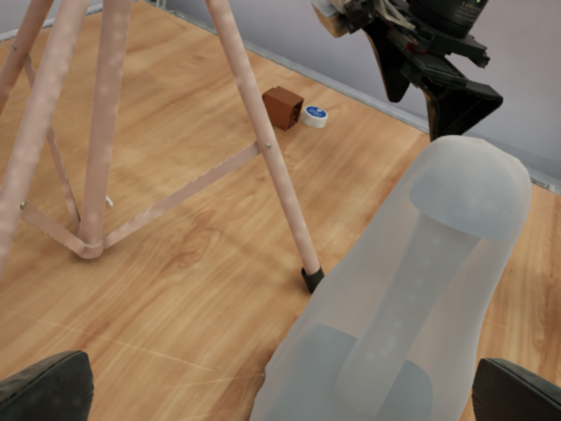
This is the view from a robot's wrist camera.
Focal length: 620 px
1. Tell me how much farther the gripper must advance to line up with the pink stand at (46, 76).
Approx. 173mm
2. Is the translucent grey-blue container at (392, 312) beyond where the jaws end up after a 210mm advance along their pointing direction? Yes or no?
No
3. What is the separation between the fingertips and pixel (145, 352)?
Approx. 292mm
